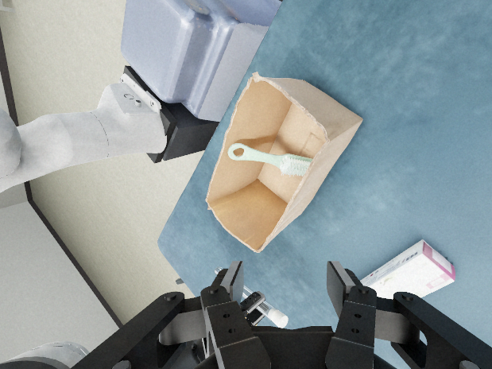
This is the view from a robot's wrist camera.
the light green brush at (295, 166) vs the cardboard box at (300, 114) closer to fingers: light green brush
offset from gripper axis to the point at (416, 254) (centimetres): 21.6 to the right / 6.5 down
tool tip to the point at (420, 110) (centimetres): 32.4
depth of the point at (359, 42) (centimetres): 35.6
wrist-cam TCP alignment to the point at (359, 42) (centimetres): 11.6 to the right / 25.4 up
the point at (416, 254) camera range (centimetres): 38.5
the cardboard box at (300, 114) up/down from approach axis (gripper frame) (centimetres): 16.7 up
